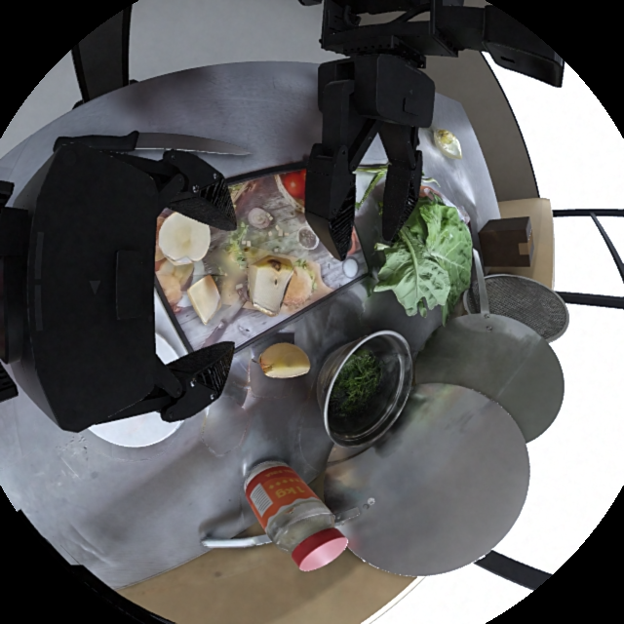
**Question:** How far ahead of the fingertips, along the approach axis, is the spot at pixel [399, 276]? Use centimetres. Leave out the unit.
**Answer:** 17.5

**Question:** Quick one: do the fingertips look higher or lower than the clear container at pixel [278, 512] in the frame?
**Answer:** higher

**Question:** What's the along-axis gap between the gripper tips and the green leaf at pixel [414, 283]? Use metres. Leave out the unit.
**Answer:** 0.177

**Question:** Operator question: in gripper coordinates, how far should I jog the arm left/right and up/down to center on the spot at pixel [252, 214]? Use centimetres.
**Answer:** left by 2.9 / up by 9.4

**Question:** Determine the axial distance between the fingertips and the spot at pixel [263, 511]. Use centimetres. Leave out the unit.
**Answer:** 2.0

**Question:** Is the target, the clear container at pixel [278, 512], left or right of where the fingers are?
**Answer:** right

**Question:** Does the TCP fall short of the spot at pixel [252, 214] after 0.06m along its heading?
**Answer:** yes

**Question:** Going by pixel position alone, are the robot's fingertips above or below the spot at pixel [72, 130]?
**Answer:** below

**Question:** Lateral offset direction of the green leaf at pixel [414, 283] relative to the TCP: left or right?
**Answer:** right

